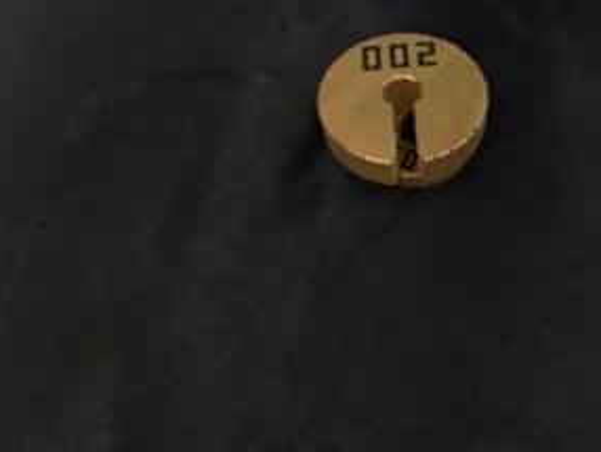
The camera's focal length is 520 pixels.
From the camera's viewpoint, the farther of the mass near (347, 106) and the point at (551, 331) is the mass near (347, 106).
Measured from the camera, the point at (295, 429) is 13.5 cm away.
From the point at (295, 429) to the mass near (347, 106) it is 9.4 cm.
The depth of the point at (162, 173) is 18.3 cm.
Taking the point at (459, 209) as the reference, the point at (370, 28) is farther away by 4.2 cm.
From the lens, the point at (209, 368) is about 14.8 cm away.
